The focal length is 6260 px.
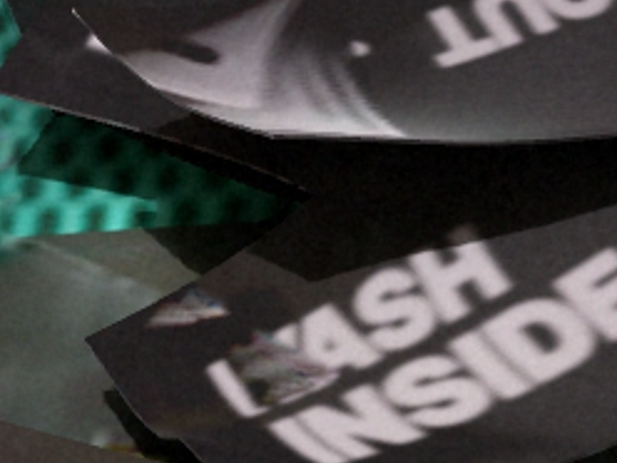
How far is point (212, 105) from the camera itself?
0.496 meters

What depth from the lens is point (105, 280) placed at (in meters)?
0.524

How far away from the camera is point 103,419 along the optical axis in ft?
1.672

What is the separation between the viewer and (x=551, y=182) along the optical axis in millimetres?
510

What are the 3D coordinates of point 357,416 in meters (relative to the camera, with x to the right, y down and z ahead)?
(0.004, 0.015, 0.491)

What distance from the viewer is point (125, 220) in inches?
20.86

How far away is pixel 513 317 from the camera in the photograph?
1.632 ft

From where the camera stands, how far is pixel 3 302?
0.524 metres

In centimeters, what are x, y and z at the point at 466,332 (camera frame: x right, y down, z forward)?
(1.3, 0.8, 49.7)

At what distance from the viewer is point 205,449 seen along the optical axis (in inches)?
19.31

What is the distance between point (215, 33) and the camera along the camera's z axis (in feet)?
1.665
